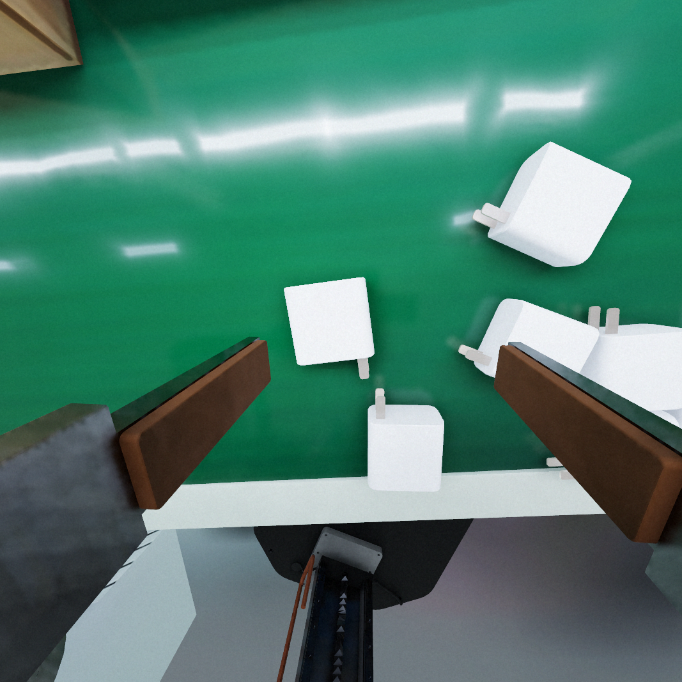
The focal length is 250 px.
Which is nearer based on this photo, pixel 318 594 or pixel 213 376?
pixel 213 376

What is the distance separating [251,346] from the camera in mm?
78

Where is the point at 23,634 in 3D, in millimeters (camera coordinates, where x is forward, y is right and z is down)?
(33, -35, 32)

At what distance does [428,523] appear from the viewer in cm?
66.4

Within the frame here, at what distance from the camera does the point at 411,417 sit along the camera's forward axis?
0.171 m

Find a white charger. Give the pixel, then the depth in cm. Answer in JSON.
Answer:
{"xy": [324, 314], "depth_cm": 15.1}

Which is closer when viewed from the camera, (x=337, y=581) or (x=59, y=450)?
(x=59, y=450)

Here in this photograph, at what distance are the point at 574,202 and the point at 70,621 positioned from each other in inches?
8.43

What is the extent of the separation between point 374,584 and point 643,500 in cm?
94.5

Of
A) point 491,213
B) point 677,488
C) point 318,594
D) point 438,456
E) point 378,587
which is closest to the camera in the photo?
point 677,488

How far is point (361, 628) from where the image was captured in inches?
22.99

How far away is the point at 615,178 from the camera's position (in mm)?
114

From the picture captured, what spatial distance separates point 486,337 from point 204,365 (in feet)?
0.559

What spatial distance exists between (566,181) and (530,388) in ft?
0.449

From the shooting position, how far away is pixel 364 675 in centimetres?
51.1

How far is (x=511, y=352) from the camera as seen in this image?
0.220 ft

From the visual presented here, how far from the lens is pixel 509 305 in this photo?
150 mm

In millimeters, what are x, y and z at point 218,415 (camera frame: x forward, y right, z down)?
(61, -27, 16)
